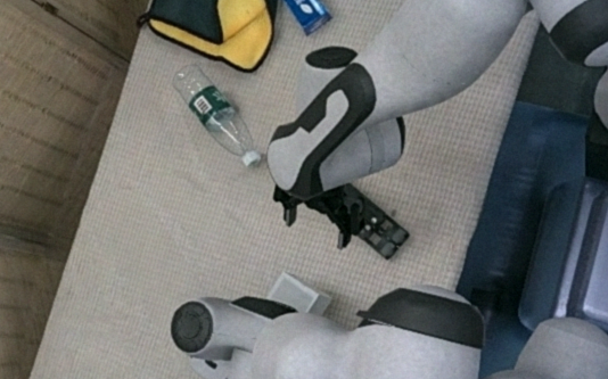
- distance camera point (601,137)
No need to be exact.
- Approximately 1.5 meters.
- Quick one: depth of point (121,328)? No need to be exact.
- Approximately 1.7 meters.
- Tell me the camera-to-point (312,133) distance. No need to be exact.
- Approximately 1.1 meters.
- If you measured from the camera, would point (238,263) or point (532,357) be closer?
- Point (532,357).
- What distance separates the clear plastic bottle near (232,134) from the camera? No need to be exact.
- Approximately 1.6 meters.
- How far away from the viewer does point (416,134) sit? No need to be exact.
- Approximately 1.6 meters.
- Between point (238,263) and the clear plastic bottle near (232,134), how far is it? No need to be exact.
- Approximately 0.2 meters.
